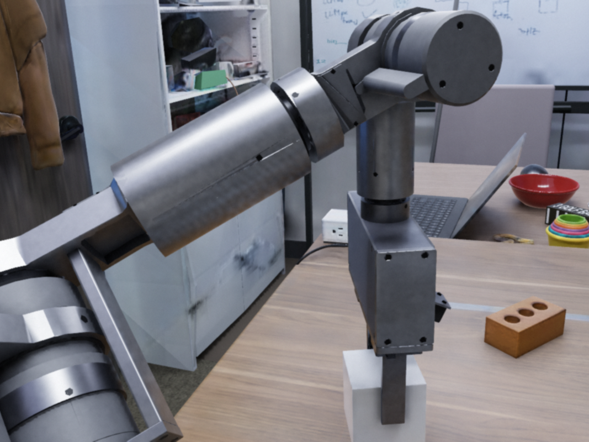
### Depth of pixel (218, 295) minus depth of the red bowl seen at (531, 188), in m? A rough figure will do.
about 0.9 meters

### Depth of the laptop seen at (443, 220) minus depth of pixel (328, 335), in m? A rough figure will do.
about 0.5 meters

### Depth of pixel (489, 156) minus depth of pixel (11, 368), in m? A rough figure will do.
about 2.0 meters

